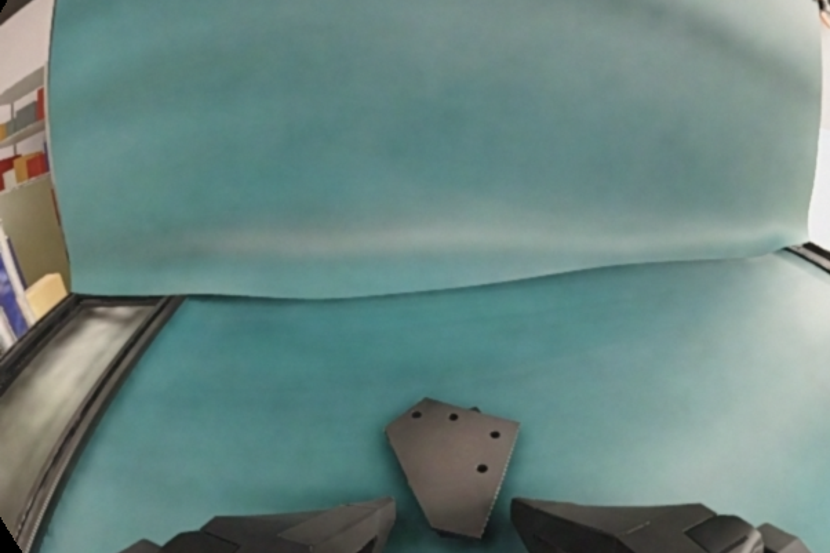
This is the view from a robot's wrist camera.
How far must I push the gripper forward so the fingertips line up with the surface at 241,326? 12 cm
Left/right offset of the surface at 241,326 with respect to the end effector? left by 16 cm
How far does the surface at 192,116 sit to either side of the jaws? left by 22 cm
